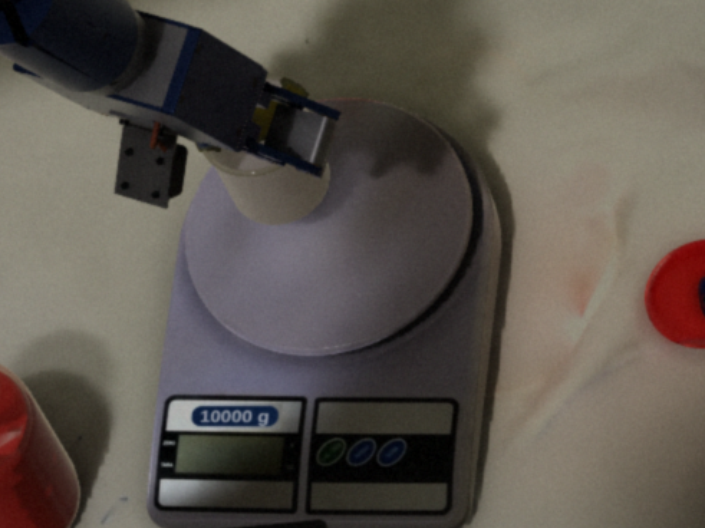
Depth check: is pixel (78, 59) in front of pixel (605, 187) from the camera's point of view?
Yep.
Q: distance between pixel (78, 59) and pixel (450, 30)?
approx 0.41 m
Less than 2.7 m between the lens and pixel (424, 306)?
Yep.
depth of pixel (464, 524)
It's about 1.98 m away.
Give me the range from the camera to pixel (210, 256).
Approximately 2.04 m.
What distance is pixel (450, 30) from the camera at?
Maybe 2.12 m.
